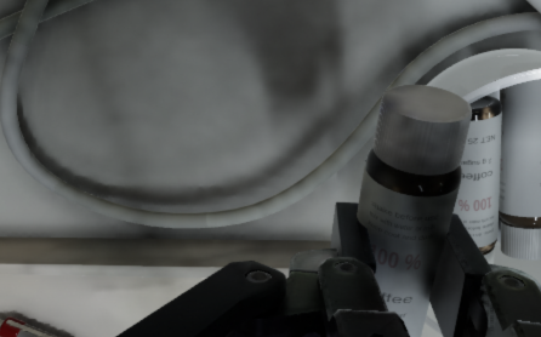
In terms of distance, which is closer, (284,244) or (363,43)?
(363,43)

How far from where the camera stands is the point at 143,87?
28.5cm

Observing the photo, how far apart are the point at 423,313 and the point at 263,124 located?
0.144m

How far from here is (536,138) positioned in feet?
0.740

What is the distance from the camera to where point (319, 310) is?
119 millimetres

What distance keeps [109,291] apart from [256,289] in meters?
0.237

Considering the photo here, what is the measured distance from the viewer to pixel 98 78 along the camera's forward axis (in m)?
0.286

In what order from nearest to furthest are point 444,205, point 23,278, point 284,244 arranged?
1. point 444,205
2. point 284,244
3. point 23,278

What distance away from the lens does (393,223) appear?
0.471 feet

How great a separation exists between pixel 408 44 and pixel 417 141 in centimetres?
14.0

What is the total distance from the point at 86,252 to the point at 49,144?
56mm

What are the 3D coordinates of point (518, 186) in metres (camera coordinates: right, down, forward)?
(0.097, 0.007, 0.232)

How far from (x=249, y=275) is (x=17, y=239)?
244 millimetres

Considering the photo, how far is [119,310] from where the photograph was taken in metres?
0.335

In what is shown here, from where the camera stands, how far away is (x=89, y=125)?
0.974 ft

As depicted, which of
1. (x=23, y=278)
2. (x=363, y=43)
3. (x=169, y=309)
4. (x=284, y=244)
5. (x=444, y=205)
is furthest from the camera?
(x=23, y=278)

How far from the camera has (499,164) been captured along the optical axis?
0.235 metres

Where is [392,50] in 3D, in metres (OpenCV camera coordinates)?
(0.053, -0.052, 0.263)

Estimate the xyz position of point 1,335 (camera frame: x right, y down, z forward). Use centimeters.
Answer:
(-14.4, 9.0, 33.4)

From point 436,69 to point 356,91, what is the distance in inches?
1.44

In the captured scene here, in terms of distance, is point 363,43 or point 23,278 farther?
point 23,278

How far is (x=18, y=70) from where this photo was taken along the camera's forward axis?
271mm

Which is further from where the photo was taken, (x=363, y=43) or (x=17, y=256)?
(x=17, y=256)
